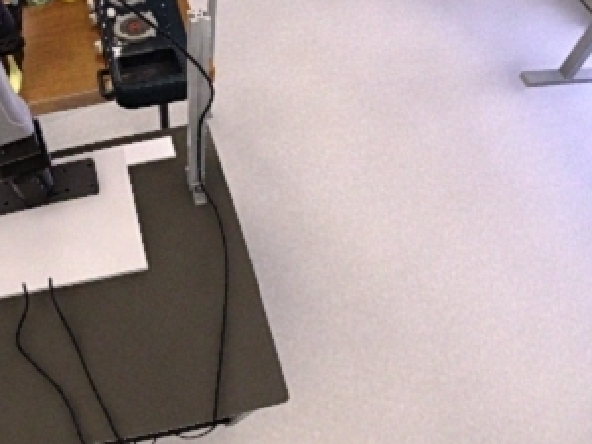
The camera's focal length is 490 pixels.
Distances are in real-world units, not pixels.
### How much is the distance from the spot at (318,222) to the spot at (241,46)?
0.81 metres

### Quick one: the spot at (537,312) nearer the lens than the spot at (444,125)? Write 1 for yes and 0 for no.
1

### How far away does the spot at (241,46) sit from the point where this was shot?
1.87 metres

### Guess how far the spot at (504,239) is from the lens.
1.68 metres

### How far does the camera sit from the spot at (375,366)?
1.37 metres

### So which is further, the spot at (318,222) or the spot at (68,403)?
the spot at (318,222)

